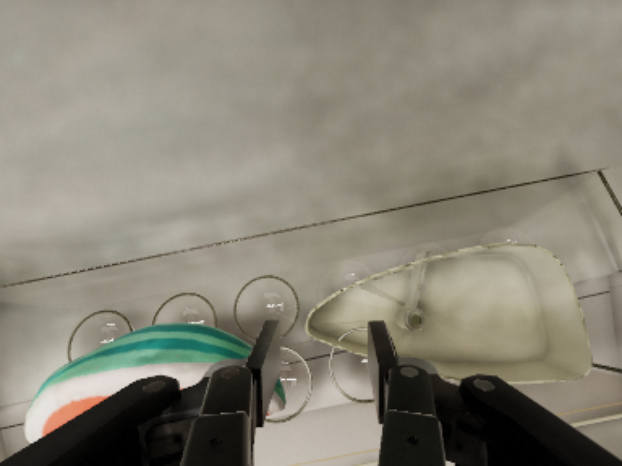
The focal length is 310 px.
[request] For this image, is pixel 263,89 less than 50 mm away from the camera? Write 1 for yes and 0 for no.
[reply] 0
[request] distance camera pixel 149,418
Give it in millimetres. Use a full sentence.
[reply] Pixel 149,418 lies at roughly 79 mm from the camera.
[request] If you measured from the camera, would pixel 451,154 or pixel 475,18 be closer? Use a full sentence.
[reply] Comparing how far pixel 451,154 and pixel 475,18 are from the camera, the nearer is pixel 475,18.
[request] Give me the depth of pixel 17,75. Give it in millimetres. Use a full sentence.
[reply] Pixel 17,75 has a depth from the camera of 96 mm.
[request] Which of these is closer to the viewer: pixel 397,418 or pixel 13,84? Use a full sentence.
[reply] Comparing pixel 397,418 and pixel 13,84, the smaller distance from the camera belongs to pixel 397,418.
